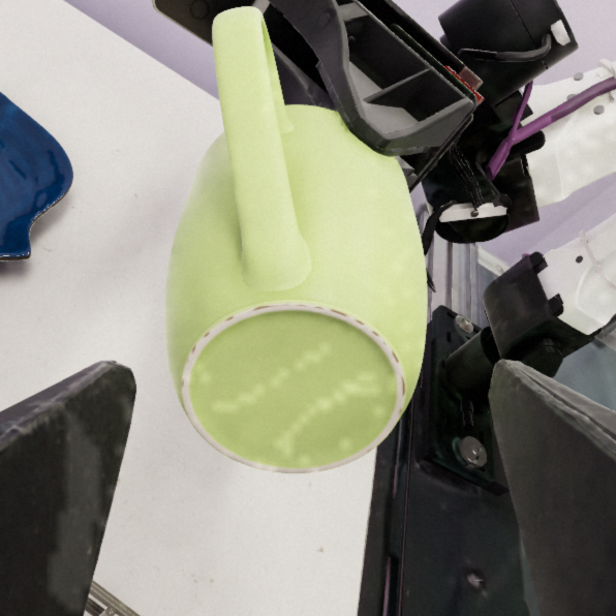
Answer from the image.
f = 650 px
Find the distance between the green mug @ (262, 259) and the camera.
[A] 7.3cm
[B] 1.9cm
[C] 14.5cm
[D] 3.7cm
C
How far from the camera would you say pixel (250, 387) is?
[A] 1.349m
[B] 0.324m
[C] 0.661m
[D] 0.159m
D
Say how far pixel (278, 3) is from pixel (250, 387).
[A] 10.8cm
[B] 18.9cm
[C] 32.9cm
B
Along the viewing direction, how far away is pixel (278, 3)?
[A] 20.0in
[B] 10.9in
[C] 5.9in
B
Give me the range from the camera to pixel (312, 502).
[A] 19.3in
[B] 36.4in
A
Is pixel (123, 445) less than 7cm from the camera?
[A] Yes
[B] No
B
